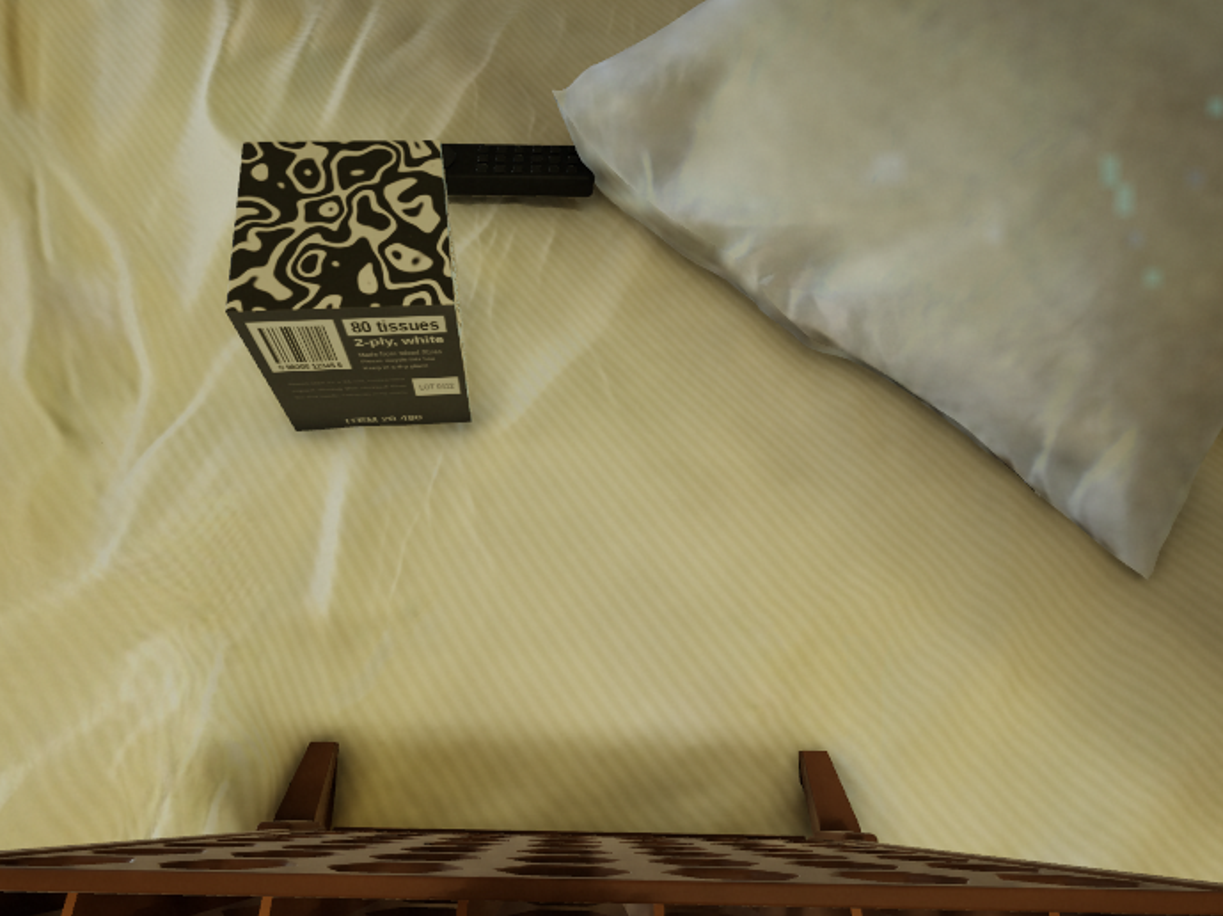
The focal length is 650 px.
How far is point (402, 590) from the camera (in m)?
0.378
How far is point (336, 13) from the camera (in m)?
0.572
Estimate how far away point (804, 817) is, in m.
0.339
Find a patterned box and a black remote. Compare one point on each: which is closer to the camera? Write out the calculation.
Patterned box: at (316, 327), depth: about 33.7 cm
Black remote: at (464, 162), depth: about 48.2 cm
Comparison: 33.7 < 48.2
Closer to the camera: patterned box
